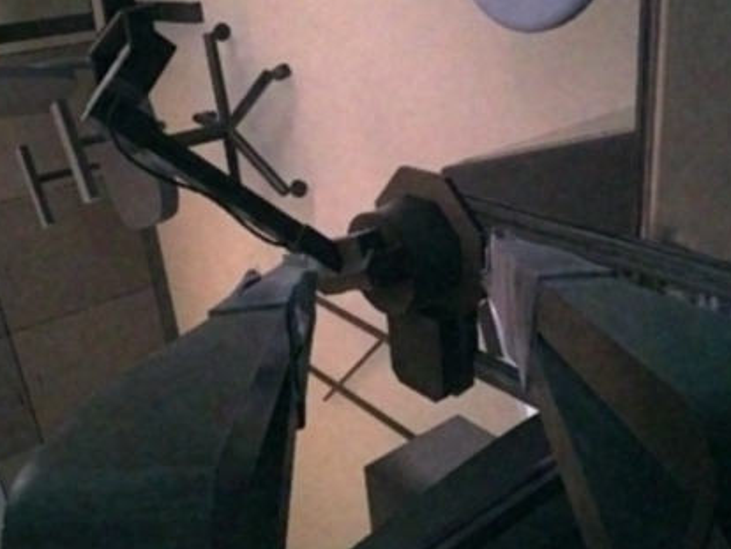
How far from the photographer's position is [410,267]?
2.242 feet

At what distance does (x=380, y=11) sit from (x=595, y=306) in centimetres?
192.9

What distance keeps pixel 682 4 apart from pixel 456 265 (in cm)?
29.9

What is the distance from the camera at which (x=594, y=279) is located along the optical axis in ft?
0.388

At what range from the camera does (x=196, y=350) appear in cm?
10.4

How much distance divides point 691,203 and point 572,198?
42.0 cm

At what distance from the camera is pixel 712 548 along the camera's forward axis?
0.250ft

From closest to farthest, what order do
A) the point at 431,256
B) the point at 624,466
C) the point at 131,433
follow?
the point at 131,433
the point at 624,466
the point at 431,256

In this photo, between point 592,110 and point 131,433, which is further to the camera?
point 592,110

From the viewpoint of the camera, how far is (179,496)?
72 mm

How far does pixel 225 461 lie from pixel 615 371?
0.157 feet

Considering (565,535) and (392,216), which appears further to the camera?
(392,216)

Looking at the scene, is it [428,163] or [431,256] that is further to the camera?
[428,163]

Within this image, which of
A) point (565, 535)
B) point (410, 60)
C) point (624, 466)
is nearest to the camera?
point (624, 466)

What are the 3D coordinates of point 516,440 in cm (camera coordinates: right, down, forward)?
(14.3, 15.7, 73.7)

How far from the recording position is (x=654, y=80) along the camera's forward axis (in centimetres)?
54.4

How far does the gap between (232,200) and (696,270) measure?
0.361 metres

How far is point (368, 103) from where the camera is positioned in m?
2.080

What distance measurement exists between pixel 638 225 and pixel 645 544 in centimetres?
52.8

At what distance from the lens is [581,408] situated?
12.1 cm

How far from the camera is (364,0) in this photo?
1956 mm

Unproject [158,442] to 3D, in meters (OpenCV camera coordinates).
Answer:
(-0.021, 0.017, 0.079)

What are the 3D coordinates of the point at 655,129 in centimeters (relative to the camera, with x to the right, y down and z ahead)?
(20.5, -10.2, 54.4)
